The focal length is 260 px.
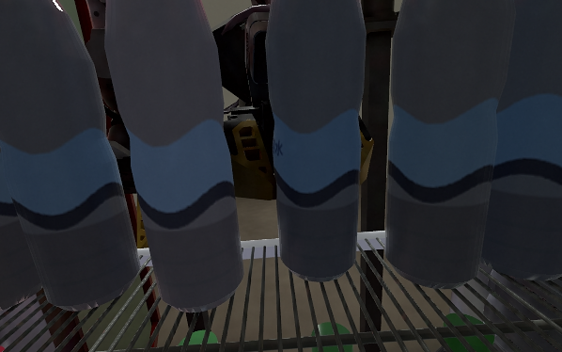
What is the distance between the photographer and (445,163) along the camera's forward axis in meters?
0.140

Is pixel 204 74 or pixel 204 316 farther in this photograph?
pixel 204 316

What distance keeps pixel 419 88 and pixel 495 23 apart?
39 millimetres

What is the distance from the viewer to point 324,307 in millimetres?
1440

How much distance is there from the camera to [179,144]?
12.8 centimetres

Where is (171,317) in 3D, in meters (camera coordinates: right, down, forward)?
(-0.616, 0.790, 1.428)

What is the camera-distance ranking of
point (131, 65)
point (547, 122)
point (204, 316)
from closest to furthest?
1. point (131, 65)
2. point (547, 122)
3. point (204, 316)

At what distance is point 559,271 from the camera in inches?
6.19

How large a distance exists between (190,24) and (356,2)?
81 millimetres

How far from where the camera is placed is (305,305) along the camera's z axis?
1.462 meters

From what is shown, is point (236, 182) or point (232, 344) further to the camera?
point (236, 182)

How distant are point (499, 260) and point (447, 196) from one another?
0.070 metres

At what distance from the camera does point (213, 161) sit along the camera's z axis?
139 mm

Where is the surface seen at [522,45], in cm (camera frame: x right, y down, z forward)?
(12.8, -6.9, 14.3)

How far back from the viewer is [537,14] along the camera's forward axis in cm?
13.6

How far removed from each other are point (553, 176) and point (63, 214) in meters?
0.271

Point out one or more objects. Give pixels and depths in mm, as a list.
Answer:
- water bottle (304, 143): 143 mm

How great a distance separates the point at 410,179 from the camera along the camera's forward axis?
152 millimetres
